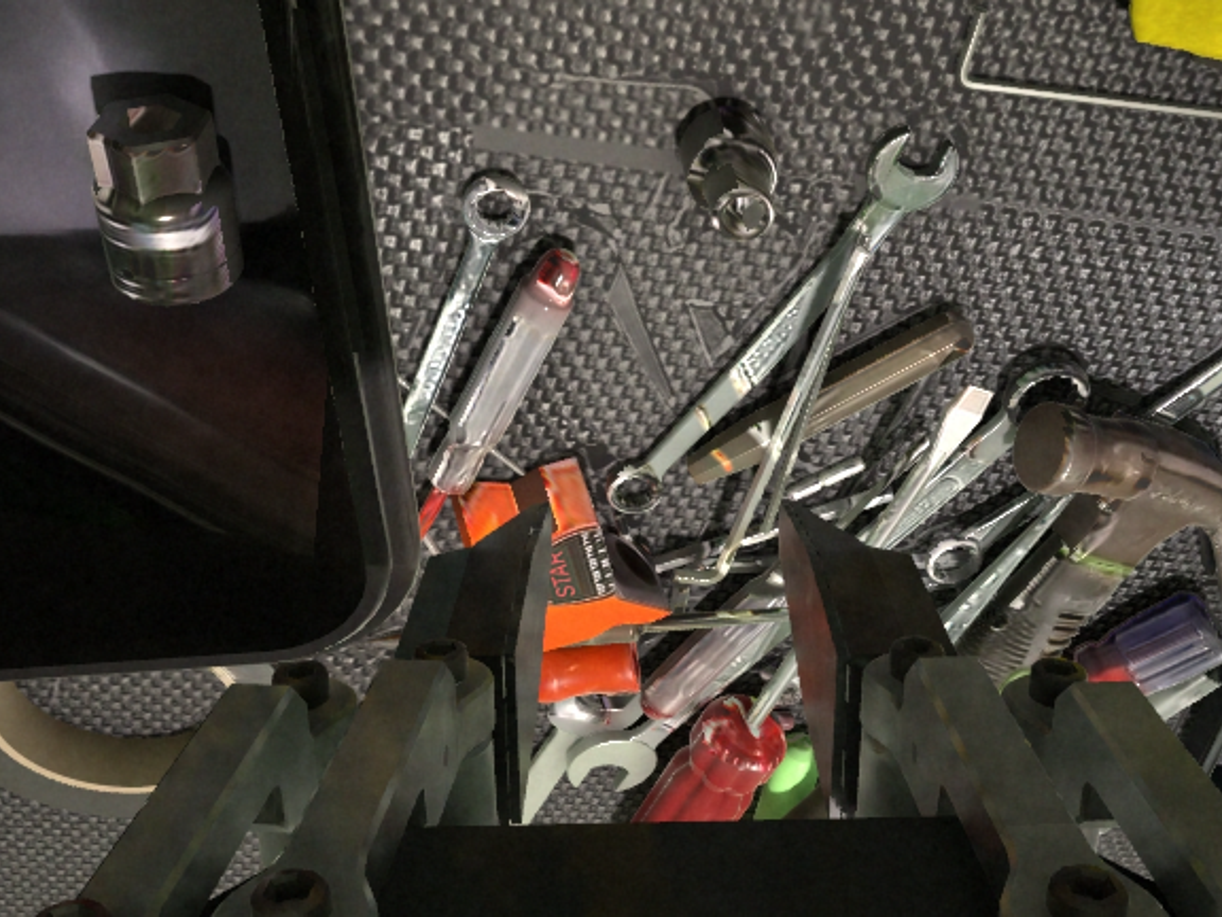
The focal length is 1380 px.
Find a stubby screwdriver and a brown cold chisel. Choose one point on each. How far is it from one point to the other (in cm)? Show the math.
Stubby screwdriver: pixel (1153, 663), depth ≈ 45.0 cm
Brown cold chisel: pixel (955, 332), depth ≈ 36.6 cm
Gap in the image plane ≈ 13.0 cm
Depth gap = 45.0 - 36.6 = 8.4 cm
Straight-line distance = √(gap in the image plane² + depth gap²) = √(13.0² + 8.4²) = 15.5 cm
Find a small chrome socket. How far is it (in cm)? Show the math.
Location: (726, 151)
Edge pixels: (687, 189), (778, 159)
Apparent size = √((778 - 687)² + (189 - 159)²) = 96 px
Actual size ≈ 2.2 cm
Depth = focal length × actual size / apparent size = 1380 × 2.2 / 96 = 31.6 cm
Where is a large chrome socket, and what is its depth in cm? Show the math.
Location: (158, 158)
Edge pixels: (146, 95), (181, 305)
Apparent size = √((181 - 146)² + (305 - 95)²) = 213 px
Actual size ≈ 4.6 cm
Depth = focal length × actual size / apparent size = 1380 × 4.6 / 213 = 29.8 cm
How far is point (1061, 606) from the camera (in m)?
0.42
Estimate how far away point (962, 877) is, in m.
0.10
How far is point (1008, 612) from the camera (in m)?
0.42
